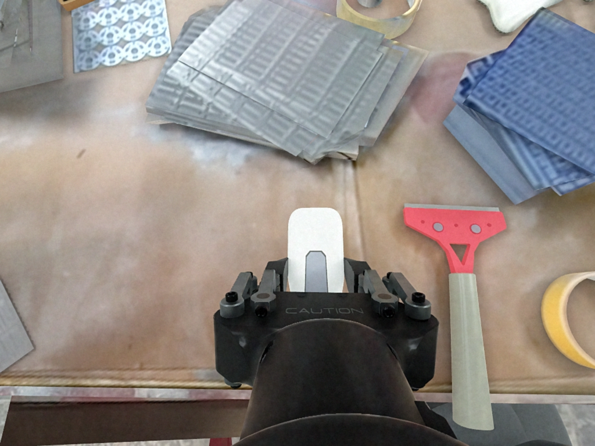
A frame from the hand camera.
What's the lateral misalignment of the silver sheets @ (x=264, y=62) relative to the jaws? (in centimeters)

From here, 5.5 centimetres left.

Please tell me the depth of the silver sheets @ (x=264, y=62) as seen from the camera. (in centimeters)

I'd say 31.8 centimetres.

